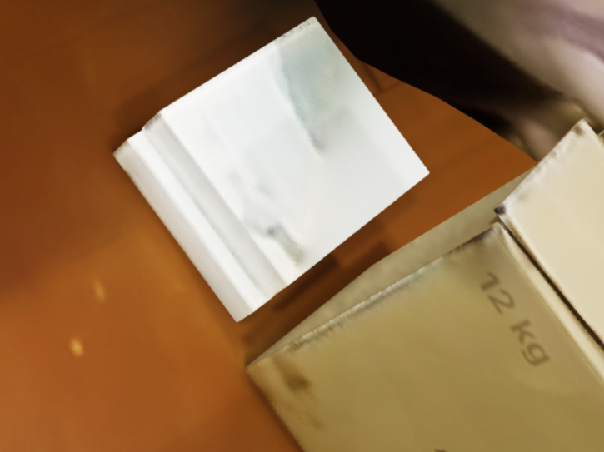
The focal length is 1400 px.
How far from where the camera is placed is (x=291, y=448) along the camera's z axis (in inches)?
31.76

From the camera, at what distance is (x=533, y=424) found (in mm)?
669

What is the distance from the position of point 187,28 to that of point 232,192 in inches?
5.48

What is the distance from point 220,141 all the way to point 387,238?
6.01 inches

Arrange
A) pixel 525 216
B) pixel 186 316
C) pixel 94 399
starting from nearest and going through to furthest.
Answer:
pixel 525 216 → pixel 94 399 → pixel 186 316

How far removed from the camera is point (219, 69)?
0.881 metres

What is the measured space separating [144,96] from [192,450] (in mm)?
216

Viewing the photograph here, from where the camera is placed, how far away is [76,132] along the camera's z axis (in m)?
0.809

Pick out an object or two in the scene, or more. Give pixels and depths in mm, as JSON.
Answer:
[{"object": "white book", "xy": [232, 286], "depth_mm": 804}]

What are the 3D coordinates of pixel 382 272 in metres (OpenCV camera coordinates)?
(0.045, 0.026, 0.780)

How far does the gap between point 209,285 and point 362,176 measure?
0.115 metres

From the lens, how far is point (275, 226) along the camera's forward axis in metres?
0.801

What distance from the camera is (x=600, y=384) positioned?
2.058ft

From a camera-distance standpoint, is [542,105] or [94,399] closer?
[542,105]

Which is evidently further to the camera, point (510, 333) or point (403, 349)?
point (403, 349)

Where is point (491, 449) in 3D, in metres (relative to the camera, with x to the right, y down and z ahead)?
(0.094, 0.111, 0.699)

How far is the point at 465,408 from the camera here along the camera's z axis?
2.284 feet

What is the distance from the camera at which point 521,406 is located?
0.669 meters
